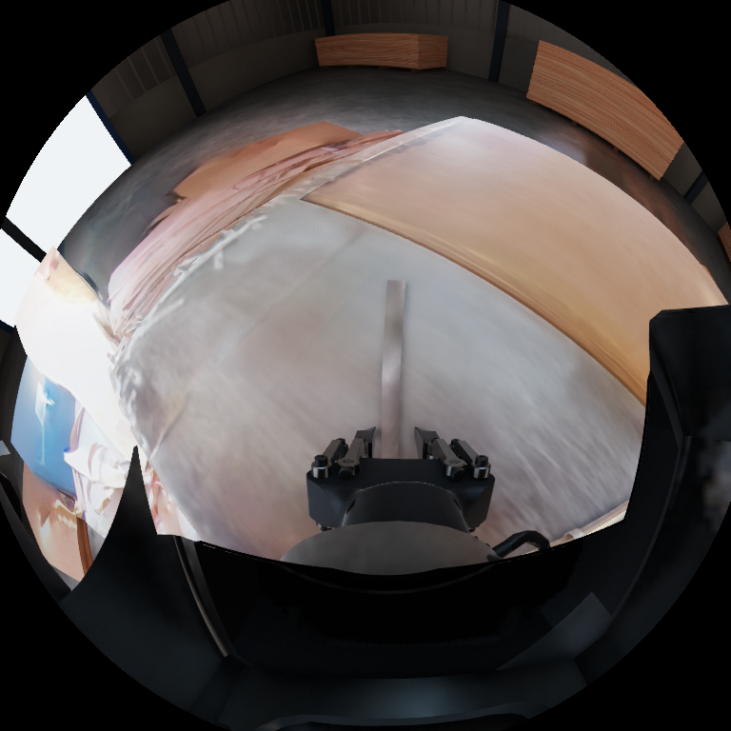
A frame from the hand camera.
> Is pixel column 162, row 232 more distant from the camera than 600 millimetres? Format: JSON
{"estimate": true}
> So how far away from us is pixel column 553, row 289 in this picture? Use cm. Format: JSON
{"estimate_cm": 27.2}
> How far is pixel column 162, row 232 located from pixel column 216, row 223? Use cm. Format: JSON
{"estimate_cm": 38.6}
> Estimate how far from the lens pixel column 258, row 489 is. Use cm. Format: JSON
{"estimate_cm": 22.4}
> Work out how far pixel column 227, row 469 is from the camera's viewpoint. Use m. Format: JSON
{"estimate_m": 0.232}
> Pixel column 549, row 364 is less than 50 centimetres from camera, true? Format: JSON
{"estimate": true}
